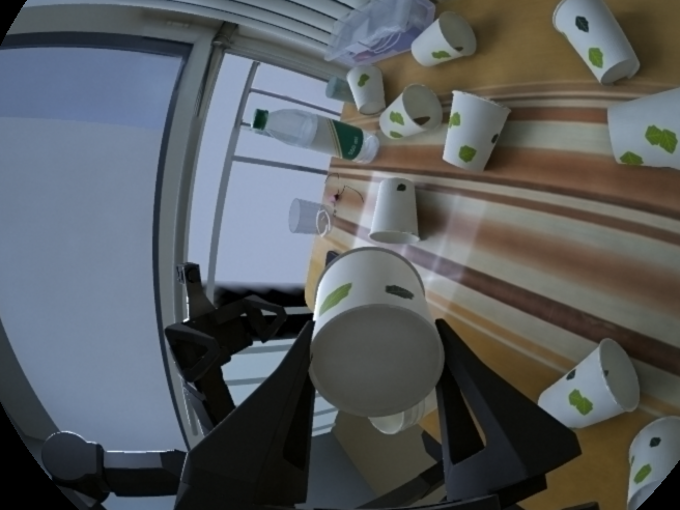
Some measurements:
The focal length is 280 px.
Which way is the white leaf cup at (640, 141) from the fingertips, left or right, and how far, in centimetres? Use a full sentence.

The left-right offset of the white leaf cup at (640, 141) with respect to the end effector is 21.2 centimetres right.

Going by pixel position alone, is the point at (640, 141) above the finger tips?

Yes.

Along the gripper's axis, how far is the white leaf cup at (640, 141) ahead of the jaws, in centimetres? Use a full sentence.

Ignoring sideways offset, the white leaf cup at (640, 141) is ahead of the fingertips along the approach axis by 6.9 centimetres.

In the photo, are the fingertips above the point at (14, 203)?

No.

